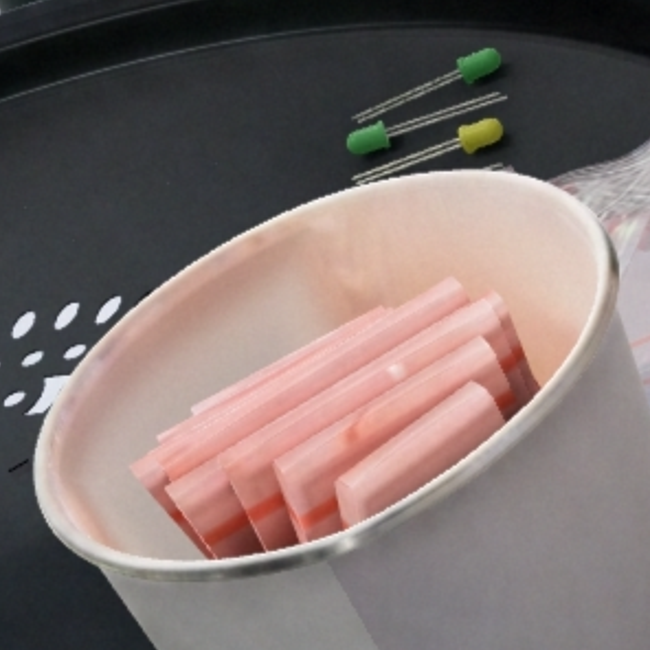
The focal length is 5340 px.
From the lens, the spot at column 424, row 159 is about 1.117 meters away.
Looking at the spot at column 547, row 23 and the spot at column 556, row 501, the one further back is the spot at column 547, row 23.
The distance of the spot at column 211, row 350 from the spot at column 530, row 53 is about 0.212 meters.
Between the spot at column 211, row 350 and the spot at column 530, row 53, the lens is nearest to the spot at column 211, row 350.
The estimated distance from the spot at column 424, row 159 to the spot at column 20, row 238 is 0.101 meters.
